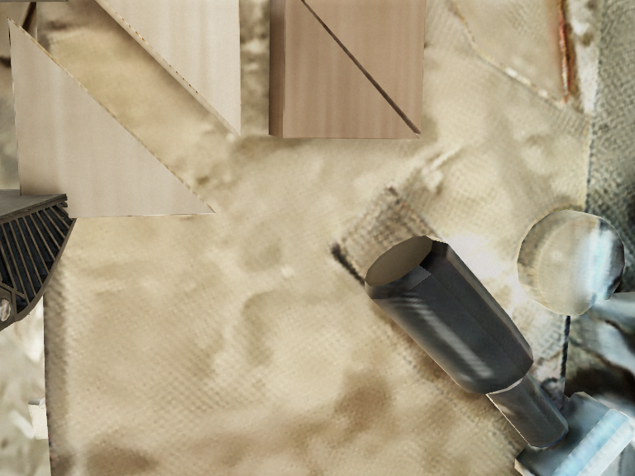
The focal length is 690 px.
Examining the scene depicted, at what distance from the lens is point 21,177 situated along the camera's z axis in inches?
6.85

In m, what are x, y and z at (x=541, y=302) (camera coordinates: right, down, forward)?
(0.093, 0.026, 0.288)

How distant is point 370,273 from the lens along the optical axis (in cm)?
23.9

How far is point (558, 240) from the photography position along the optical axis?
0.924 ft

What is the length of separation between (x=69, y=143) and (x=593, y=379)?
0.740ft

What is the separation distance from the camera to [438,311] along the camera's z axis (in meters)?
0.225

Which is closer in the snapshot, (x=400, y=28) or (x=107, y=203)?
(x=107, y=203)

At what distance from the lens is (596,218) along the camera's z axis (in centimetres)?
28.5

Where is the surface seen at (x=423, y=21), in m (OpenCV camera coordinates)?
(0.036, -0.074, 0.238)

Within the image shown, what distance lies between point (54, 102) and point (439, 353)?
0.146 meters

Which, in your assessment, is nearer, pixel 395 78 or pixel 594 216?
pixel 395 78

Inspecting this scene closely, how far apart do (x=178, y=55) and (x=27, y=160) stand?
0.065m

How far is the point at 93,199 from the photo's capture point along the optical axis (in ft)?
0.590

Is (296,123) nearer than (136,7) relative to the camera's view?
No

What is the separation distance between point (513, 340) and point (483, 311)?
0.057ft

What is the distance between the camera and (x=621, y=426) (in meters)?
0.254

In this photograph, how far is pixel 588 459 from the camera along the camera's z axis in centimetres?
25.4
